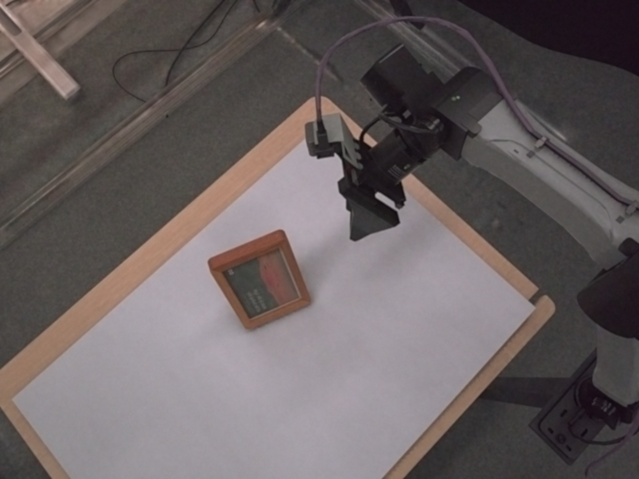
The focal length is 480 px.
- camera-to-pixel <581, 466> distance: 128 centimeters
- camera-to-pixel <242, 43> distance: 165 centimeters
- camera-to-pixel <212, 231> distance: 86 centimeters
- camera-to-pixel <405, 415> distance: 77 centimeters
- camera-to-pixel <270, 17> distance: 168 centimeters
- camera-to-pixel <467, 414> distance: 132 centimeters
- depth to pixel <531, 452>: 129 centimeters
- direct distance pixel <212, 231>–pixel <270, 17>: 112 centimeters
